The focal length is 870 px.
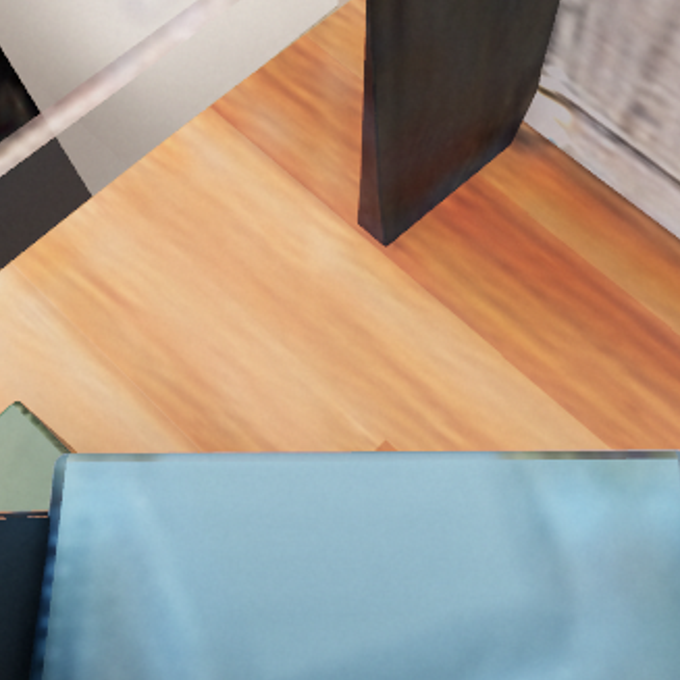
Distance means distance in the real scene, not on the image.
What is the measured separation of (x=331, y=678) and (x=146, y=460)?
26 mm

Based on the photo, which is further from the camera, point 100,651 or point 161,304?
point 161,304

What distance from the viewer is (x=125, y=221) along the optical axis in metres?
0.201

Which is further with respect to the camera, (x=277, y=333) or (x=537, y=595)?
(x=277, y=333)

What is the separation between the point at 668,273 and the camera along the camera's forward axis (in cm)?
19.1

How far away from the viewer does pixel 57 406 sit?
18.4cm

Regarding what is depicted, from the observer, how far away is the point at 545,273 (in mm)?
192

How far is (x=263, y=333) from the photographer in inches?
7.43

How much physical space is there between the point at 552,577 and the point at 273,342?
119 mm

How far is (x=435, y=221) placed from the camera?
7.82 inches

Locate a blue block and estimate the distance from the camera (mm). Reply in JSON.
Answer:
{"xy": [288, 610], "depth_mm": 75}

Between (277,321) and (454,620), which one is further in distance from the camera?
(277,321)

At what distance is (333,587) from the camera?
7.6cm

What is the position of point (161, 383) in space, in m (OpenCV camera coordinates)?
(-0.038, 0.009, 0.185)

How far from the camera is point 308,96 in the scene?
0.702ft

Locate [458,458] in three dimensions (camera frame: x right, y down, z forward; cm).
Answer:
(1.1, 1.1, 8.0)

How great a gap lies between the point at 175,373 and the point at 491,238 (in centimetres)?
7.6
